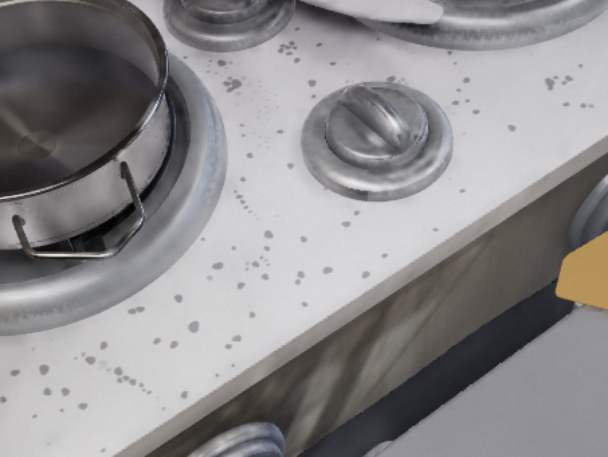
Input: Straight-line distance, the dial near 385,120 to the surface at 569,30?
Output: ~9.6 centimetres
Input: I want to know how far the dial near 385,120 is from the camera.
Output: ~33.2 centimetres
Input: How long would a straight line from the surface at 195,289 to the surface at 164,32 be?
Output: ~12.4 centimetres
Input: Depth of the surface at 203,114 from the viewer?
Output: ~34.9 centimetres
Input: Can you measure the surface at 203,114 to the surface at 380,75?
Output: ~7.0 centimetres
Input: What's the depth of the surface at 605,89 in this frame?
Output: ~36.1 centimetres
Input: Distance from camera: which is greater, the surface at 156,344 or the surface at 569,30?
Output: the surface at 569,30
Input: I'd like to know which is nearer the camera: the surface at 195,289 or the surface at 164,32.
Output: the surface at 195,289
